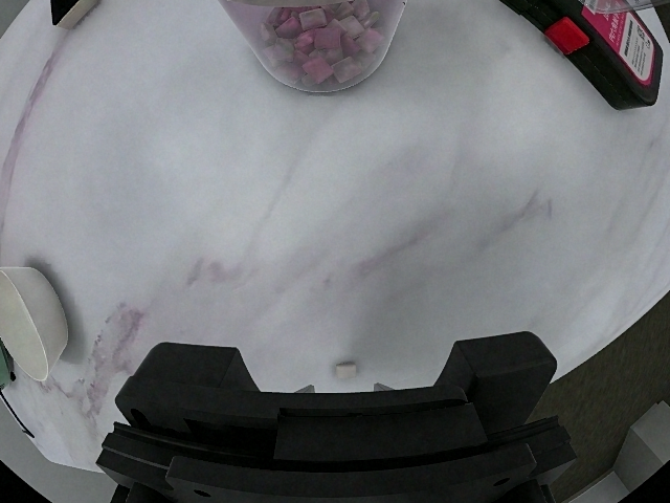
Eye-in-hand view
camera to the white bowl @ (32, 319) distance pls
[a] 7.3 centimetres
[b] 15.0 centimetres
[b] 15.0 centimetres
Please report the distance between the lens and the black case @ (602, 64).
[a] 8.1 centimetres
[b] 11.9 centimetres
[b] 11.9 centimetres
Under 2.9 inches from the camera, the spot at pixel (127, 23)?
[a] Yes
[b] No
[b] No
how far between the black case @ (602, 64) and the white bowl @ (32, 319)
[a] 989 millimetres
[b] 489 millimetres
[b] 489 millimetres
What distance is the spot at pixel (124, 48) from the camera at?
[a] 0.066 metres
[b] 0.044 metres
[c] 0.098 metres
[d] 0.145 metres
[d] 0.145 metres
